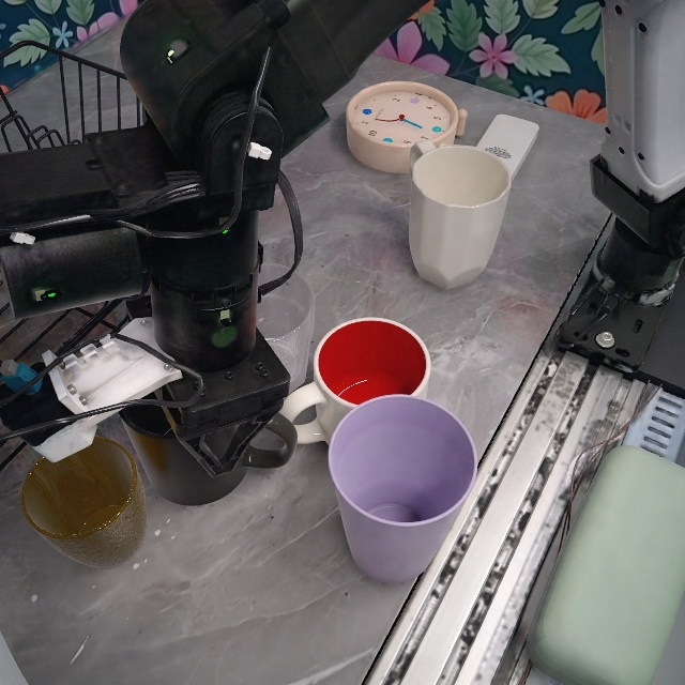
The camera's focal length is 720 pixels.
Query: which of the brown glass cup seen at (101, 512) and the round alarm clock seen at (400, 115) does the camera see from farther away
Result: the round alarm clock
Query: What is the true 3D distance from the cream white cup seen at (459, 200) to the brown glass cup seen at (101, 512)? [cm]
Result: 41.4 centimetres
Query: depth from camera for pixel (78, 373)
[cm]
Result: 38.4 centimetres
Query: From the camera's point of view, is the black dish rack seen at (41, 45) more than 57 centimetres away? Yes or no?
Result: yes
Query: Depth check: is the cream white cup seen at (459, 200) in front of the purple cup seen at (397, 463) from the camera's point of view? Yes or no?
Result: no
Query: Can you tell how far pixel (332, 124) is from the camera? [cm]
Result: 84.1 centimetres
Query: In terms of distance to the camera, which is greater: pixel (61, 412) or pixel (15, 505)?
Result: pixel (15, 505)
